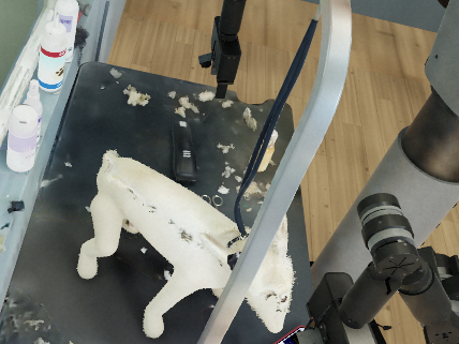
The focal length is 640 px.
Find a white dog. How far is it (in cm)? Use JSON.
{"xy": [119, 202], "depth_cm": 108.4}
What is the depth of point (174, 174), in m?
1.378
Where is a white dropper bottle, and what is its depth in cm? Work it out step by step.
Position in the image: (50, 65)
Endpoints: (38, 62), (64, 65)
Size in the image = √((64 − 38)² + (65 − 62)²) = 26 px
Actual size ≈ 5.1 cm
Depth = focal length × actual size ÷ size in the image = 640 × 5.1 ÷ 26 = 125.5 cm
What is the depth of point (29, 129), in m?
1.083
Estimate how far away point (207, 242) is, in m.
0.917
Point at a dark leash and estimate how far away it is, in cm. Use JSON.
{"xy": [266, 128], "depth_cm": 80.3}
